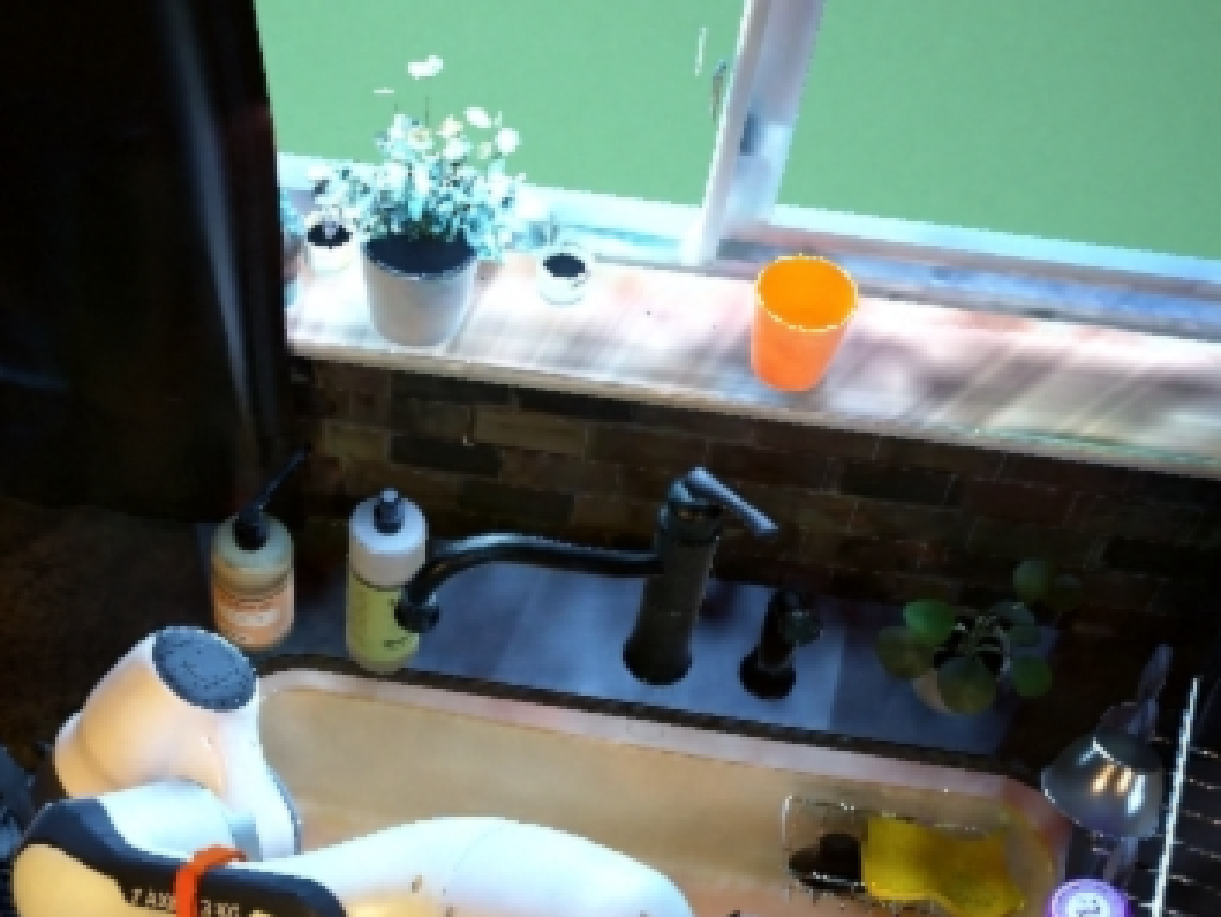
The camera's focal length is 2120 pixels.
The span of the orange cup located at 821,316 along its longest direction is 0.10 meters.
The z-distance from the camera to the small potted plant located at 939,648 is 1.71 meters.
The width across the orange cup located at 821,316 works out to 0.07 meters.
The faucet located at 648,652 and the orange cup located at 821,316 are 0.32 meters apart.
